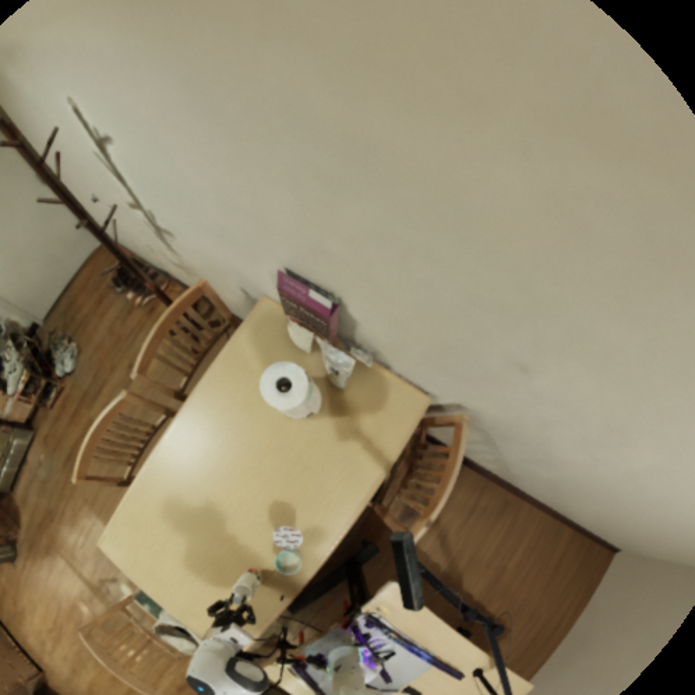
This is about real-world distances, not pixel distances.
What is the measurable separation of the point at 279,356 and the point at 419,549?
4.749ft

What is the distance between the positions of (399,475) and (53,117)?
245.5 centimetres

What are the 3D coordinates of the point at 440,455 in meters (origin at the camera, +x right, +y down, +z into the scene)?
(0.576, 0.646, 1.783)

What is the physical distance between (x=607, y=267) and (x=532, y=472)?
1270 mm

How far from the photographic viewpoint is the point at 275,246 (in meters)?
0.80

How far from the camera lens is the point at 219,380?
3.538 feet

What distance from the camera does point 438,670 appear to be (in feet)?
2.52

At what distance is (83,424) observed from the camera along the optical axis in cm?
164.7

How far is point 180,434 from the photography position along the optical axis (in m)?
1.00

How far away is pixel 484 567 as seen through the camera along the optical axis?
156.5cm

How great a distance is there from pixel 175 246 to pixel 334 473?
3.983 ft

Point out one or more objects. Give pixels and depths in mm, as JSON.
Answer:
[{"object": "white paper towel roll", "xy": [307, 395], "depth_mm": 807}, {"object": "chair", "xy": [95, 438], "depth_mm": 891}]

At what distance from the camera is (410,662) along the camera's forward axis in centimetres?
77.7

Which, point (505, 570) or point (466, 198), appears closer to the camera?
point (466, 198)

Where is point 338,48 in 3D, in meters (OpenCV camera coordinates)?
(0.004, -0.355, 0.254)

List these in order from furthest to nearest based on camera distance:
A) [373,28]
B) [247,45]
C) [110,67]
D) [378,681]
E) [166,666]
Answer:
[166,666], [378,681], [110,67], [247,45], [373,28]

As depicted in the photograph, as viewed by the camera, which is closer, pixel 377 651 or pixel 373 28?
pixel 373 28

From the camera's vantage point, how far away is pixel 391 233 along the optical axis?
53.5cm
